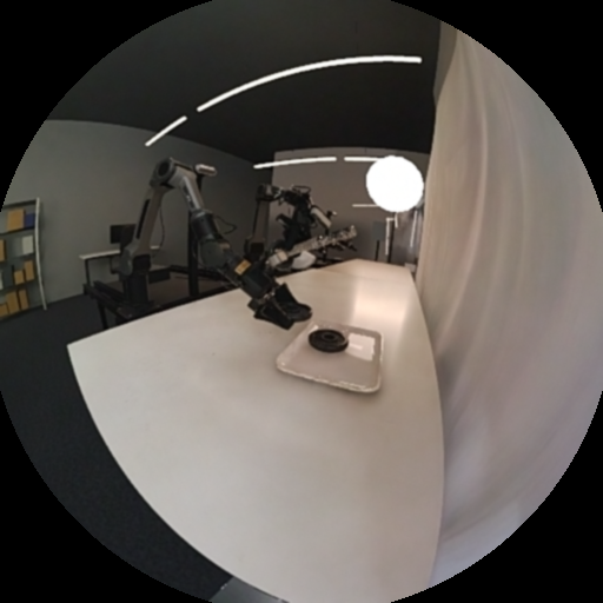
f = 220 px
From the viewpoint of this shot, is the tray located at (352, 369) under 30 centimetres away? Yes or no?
No.

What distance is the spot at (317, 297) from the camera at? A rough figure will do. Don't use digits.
Eighty-six centimetres.

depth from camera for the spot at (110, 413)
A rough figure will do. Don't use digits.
Twenty centimetres.

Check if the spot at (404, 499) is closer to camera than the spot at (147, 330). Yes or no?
Yes.

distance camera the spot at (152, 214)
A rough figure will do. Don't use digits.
Forty-six centimetres.

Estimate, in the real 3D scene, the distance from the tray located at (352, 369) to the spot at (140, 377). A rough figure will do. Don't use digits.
Thirty-nine centimetres.

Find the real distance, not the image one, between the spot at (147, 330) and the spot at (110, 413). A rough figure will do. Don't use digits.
Twenty-nine centimetres.

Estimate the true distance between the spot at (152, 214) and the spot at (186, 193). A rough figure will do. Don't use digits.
Fifteen centimetres.

